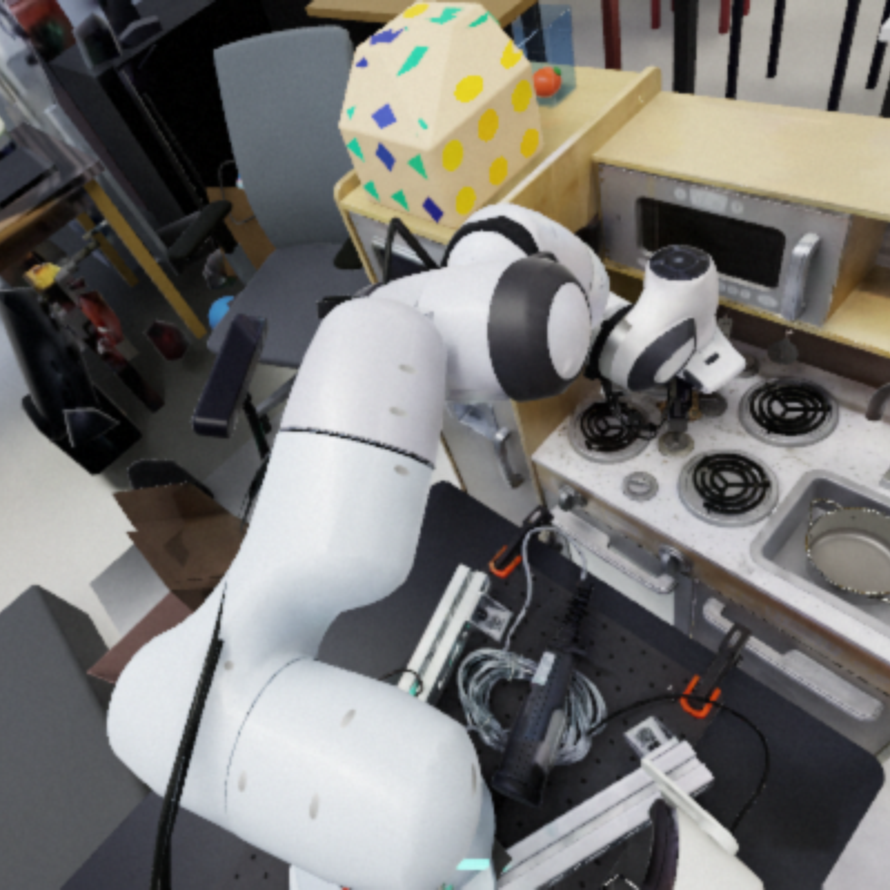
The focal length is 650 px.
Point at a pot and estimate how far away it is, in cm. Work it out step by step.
Pixel: (842, 552)
Opposite edges: (862, 604), (870, 509)
Span in pixels = √((870 - 862)² + (604 - 509)²) = 95 px
Real span ≈ 13.5 cm
Depth = focal length × real span / span in pixels = 650 × 13.5 / 95 = 92.4 cm
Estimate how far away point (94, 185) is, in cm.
212.5
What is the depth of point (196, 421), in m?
0.656
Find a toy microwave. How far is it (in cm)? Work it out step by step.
Pixel: (759, 270)
Opposite edges: (603, 220), (838, 270)
Span in pixels = √((838 - 603)² + (270 - 220)²) = 240 px
Real span ≈ 30.3 cm
Depth = focal length × real span / span in pixels = 650 × 30.3 / 240 = 82.1 cm
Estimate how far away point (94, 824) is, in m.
1.324
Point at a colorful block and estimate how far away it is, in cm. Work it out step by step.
Pixel: (434, 154)
Opposite edges: (358, 177), (518, 47)
Span in pixels = √((518 - 358)² + (177 - 47)²) = 206 px
Real span ≈ 24.7 cm
Depth = focal length × real span / span in pixels = 650 × 24.7 / 206 = 77.9 cm
